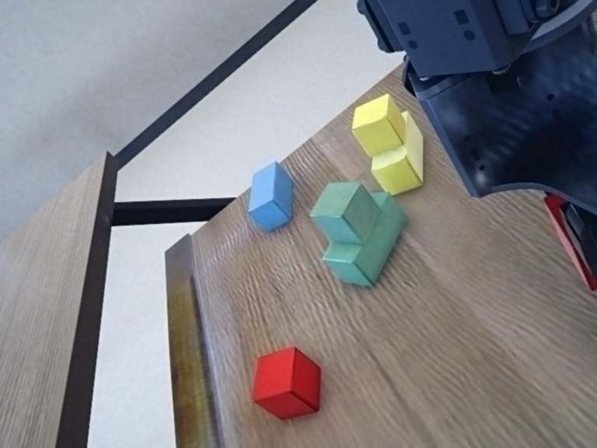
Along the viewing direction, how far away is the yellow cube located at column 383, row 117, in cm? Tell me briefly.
I'd estimate 34.0 centimetres.
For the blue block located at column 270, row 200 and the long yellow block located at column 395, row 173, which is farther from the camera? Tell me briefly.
The blue block is more distant.
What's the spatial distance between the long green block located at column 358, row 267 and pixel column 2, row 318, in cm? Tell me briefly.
Somewhere around 24.6 centimetres.
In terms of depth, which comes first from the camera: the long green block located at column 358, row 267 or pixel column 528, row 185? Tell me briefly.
Closer: pixel column 528, row 185
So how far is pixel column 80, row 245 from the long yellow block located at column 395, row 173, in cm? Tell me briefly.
Estimated: 23.0 centimetres.
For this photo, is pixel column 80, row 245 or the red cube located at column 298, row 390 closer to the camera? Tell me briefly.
The red cube located at column 298, row 390, I think.
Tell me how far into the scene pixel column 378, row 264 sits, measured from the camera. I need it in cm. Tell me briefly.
I'd say 32.5 centimetres.
